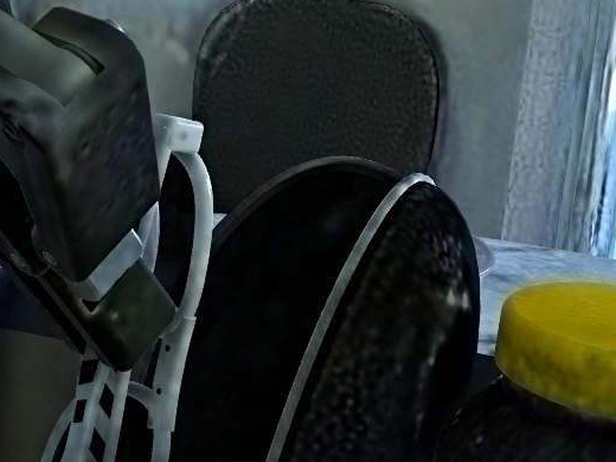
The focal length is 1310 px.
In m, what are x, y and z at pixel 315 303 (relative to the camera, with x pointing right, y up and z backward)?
(0.002, -0.023, -0.423)

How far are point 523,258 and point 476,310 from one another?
571mm

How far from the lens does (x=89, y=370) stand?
0.32 meters

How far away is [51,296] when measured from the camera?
300 mm

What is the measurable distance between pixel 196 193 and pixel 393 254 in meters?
0.06

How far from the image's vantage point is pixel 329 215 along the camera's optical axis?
1.365 ft

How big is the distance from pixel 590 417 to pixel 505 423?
22 mm

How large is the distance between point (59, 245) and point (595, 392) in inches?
5.00

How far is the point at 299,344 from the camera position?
42.3 cm

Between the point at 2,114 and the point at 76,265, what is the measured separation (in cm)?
4.8

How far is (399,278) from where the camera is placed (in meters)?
0.34

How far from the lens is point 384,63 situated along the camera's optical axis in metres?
1.93

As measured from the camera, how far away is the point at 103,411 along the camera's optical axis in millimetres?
321

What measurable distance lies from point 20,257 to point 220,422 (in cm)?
15.5

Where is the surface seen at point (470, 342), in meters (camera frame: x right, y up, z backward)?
(0.044, -0.030, -0.364)

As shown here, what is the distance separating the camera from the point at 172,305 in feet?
1.04

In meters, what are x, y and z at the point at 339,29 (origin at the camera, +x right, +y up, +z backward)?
(0.048, 0.304, -1.963)

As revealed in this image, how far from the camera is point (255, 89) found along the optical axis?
2041 millimetres
